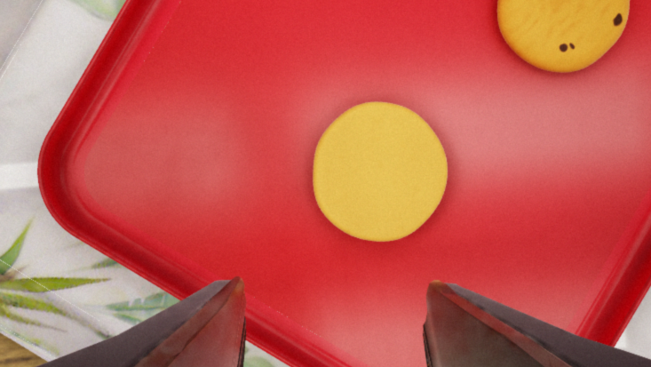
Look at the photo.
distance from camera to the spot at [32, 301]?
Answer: 17.7 centimeters
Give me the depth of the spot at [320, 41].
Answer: 18.3 centimeters
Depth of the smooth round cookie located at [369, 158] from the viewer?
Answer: 17.2 centimeters
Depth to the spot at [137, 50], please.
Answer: 18.1 centimeters
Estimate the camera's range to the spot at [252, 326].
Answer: 18.1 centimeters
